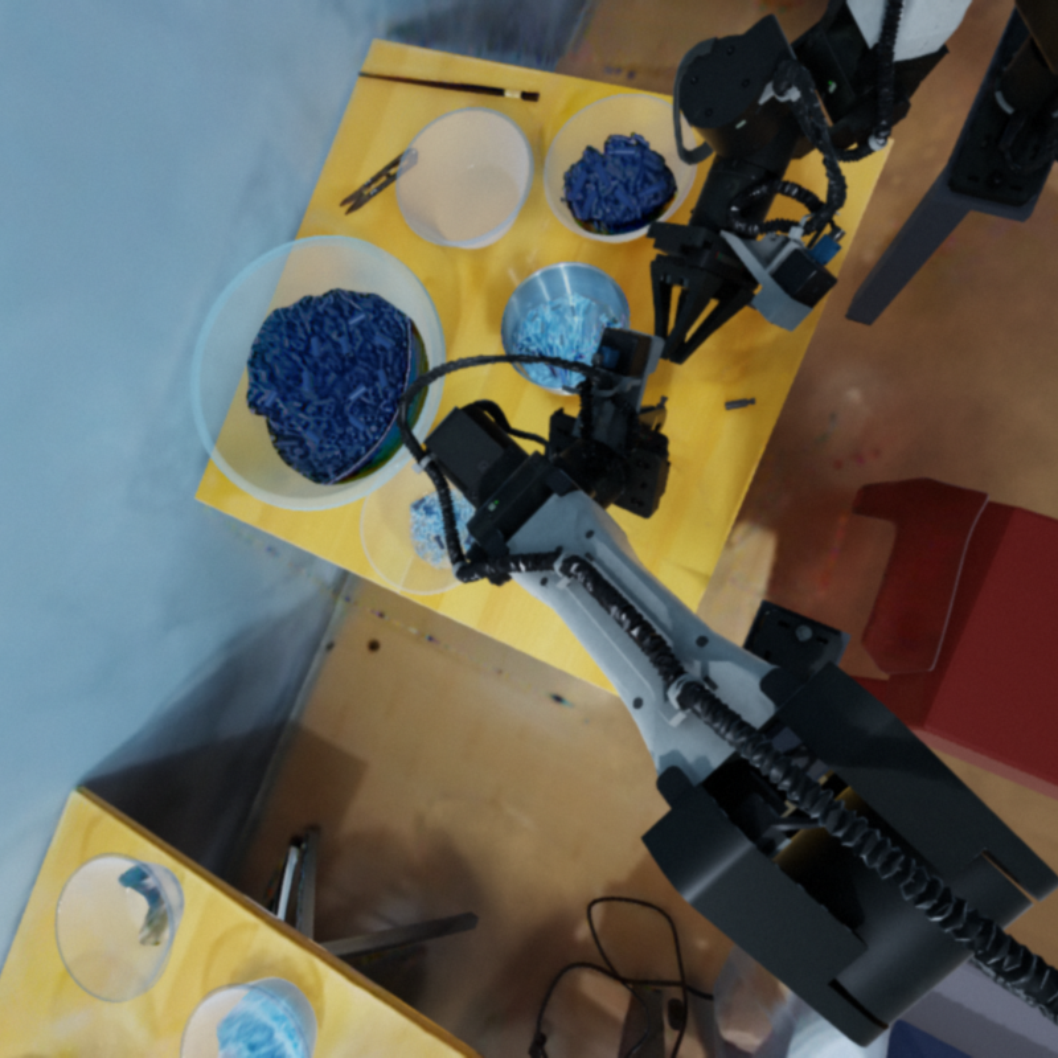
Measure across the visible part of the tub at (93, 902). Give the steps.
True size ≈ 15.7 cm
Opposite edges: (93, 996), (135, 858)
Apparent size = √((135 − 93)² + (996 − 858)²) = 144 px
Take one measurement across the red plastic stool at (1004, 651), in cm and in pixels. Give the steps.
True size ≈ 32.2 cm
Opposite edges: (967, 763), (1050, 517)
Apparent size = √((1050 − 967)² + (763 − 517)²) = 260 px
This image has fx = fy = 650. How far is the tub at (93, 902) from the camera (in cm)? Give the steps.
Distance from the camera = focal length × true size ÷ apparent size = 650 × 15.7 ÷ 144 = 70.9 cm
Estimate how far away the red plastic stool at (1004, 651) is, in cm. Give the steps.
Distance from the camera = focal length × true size ÷ apparent size = 650 × 32.2 ÷ 260 = 80.5 cm
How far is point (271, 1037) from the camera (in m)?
0.683
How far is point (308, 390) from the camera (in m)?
0.697
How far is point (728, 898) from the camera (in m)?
0.215
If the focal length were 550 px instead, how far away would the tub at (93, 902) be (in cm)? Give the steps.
Distance from the camera = focal length × true size ÷ apparent size = 550 × 15.7 ÷ 144 = 60.0 cm
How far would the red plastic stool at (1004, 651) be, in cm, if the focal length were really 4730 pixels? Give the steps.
Distance from the camera = focal length × true size ÷ apparent size = 4730 × 32.2 ÷ 260 = 585.8 cm
